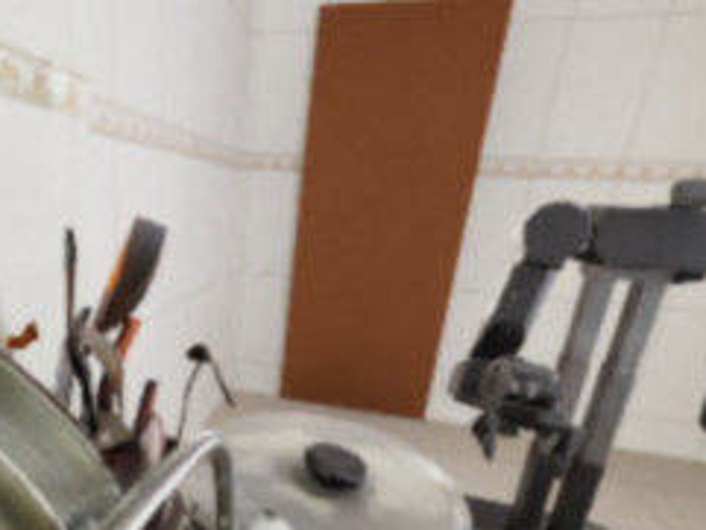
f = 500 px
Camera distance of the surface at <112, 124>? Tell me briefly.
Depth: 1.34 m.

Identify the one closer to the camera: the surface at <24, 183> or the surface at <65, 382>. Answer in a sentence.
It's the surface at <65, 382>.

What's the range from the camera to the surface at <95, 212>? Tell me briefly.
Close to 1.25 m.

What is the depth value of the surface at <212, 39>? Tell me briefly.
About 2.18 m from the camera.

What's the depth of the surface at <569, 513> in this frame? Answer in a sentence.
It's roughly 1.43 m from the lens.

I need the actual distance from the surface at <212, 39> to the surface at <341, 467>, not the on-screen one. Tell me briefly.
Somewhere around 2.16 m.

